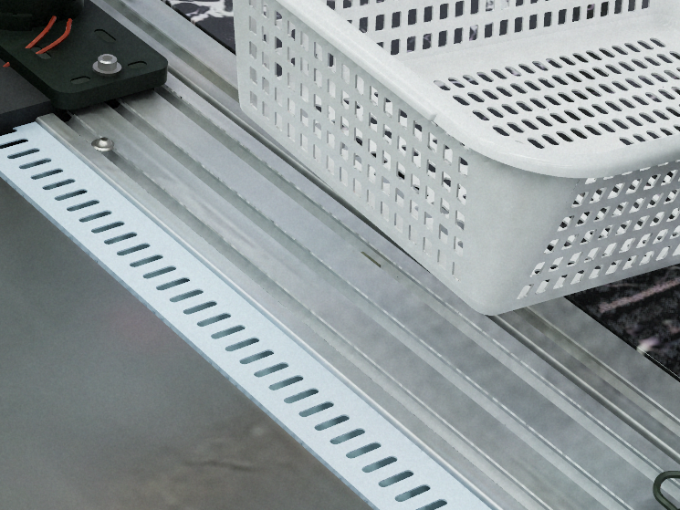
For the white plastic basket @ [508, 212] and the surface at [212, 218], whose distance to the camera is larger?
Answer:
the surface at [212, 218]
Where along the depth axis is the surface at [47, 283], counting from the camera?
Answer:
103.7 centimetres
Is the distance from the camera to the surface at [519, 239] smaller than the distance from the camera to the surface at [214, 199]?
Answer:
yes
Which sits further from the lens, the surface at [351, 38] or the surface at [99, 54]?
Answer:
the surface at [99, 54]
Checking: how far is the surface at [601, 68] from my camera right now?
Answer:
117.2 centimetres
How far is it from the white plastic basket @ [508, 212] over to the surface at [212, 218]?
Answer:
22.7 centimetres
